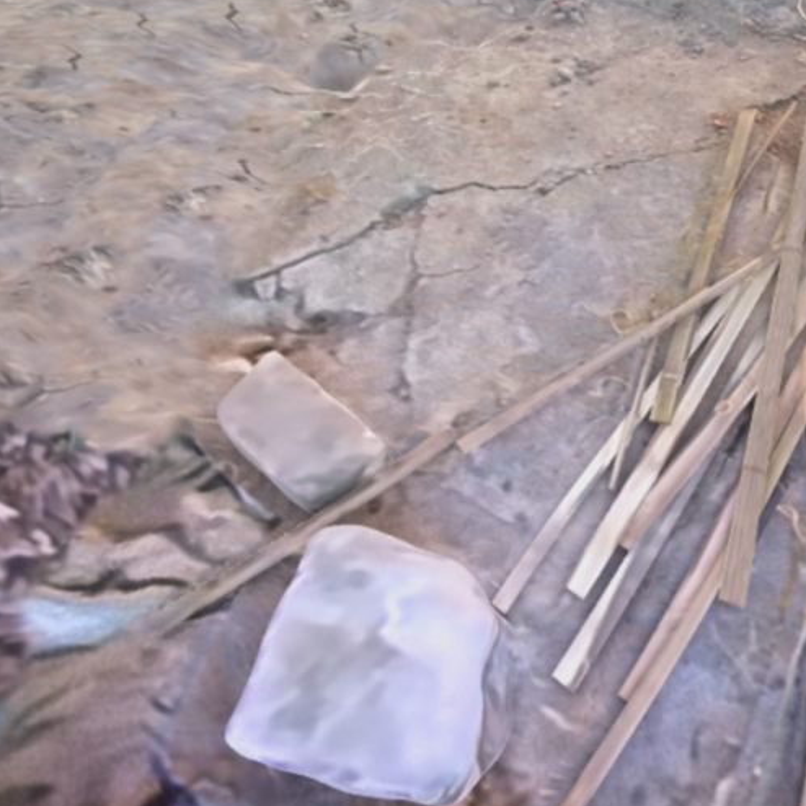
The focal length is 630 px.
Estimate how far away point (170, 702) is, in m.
0.621
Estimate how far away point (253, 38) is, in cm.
153.0
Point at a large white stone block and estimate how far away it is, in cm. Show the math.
Position in the image: (429, 658)
Edges: (267, 627), (511, 720)
Span in the image = √((511 - 267)² + (720 - 627)²) = 261 px
True span ≈ 26.7 cm
Depth = focal length · true span / span in the image = 630 · 26.7 / 261 = 64.4 cm
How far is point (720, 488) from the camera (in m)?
0.763
